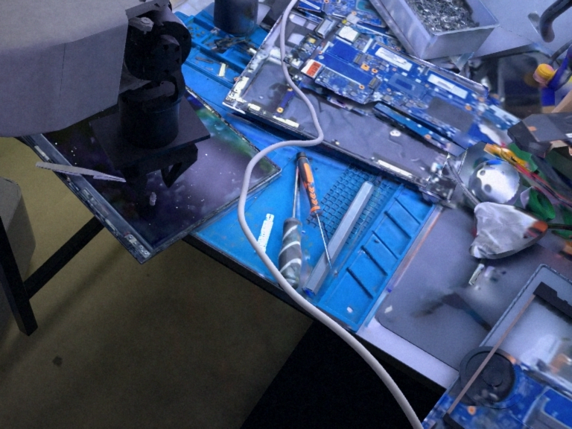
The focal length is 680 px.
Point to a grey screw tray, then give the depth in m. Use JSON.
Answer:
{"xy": [459, 45], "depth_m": 0.970}

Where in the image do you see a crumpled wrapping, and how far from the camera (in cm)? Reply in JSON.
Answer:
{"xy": [518, 226], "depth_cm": 80.4}

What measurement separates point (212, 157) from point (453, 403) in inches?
15.69

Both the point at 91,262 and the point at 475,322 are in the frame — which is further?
the point at 91,262

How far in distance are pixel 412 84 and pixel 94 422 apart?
3.121ft

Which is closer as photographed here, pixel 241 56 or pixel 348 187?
pixel 348 187

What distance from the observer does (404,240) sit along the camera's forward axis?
81.4cm

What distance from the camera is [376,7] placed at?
1.037 meters

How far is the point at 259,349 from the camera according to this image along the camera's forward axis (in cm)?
154.4

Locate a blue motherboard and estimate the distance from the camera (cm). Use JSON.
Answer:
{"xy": [363, 74], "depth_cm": 92.1}

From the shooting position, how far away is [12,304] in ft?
4.585

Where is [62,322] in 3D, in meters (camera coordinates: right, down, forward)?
(-0.498, 0.240, 1.524)

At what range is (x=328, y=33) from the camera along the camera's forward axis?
95.0 cm

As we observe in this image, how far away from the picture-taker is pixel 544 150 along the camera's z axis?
775 mm

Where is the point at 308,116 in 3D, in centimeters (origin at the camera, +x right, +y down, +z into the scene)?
(2.9, -12.7, 88.6)

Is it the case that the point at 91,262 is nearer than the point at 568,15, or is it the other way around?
the point at 568,15

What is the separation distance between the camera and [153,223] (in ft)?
2.527

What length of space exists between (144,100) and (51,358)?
3.351ft

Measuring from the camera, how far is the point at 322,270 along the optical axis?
29.73 inches

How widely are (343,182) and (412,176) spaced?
8.7 cm

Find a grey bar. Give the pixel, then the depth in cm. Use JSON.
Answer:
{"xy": [349, 219], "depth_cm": 80.4}
